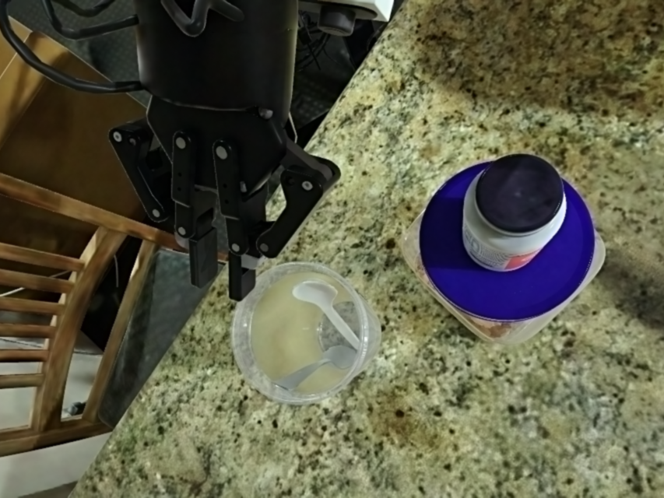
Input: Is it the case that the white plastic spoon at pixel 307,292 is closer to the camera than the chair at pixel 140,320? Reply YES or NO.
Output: YES
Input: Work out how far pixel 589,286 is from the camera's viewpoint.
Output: 0.476 m
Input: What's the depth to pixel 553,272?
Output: 0.325 m
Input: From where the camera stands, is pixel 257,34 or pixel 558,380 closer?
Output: Pixel 257,34
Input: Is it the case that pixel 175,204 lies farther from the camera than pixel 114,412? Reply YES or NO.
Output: NO
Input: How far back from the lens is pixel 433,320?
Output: 0.506 m
